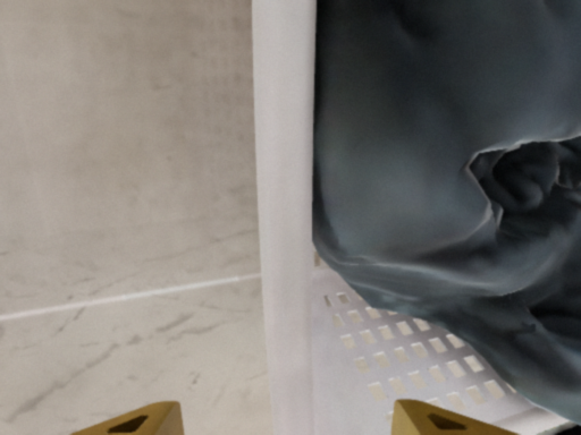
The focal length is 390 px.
Which is closer to the end-of-arm tool, the surface at (499, 92) or the surface at (285, 259)? The surface at (285, 259)
left/right + up/down from the tool axis to the surface at (295, 207) 2 millimeters to the right, 42 millimeters up
Measured only along the gripper's pointing direction, how far away from the fingertips is the surface at (295, 207)? 25 millimeters
